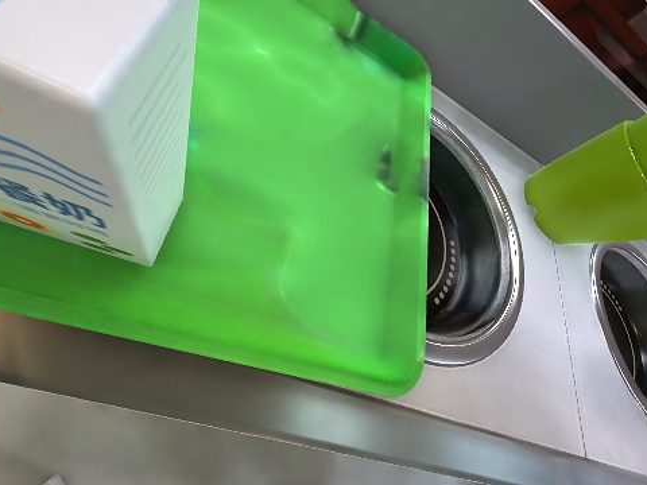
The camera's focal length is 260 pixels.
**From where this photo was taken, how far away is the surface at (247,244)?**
140 millimetres

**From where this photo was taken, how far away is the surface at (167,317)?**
102 millimetres

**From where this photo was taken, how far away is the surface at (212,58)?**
163 millimetres

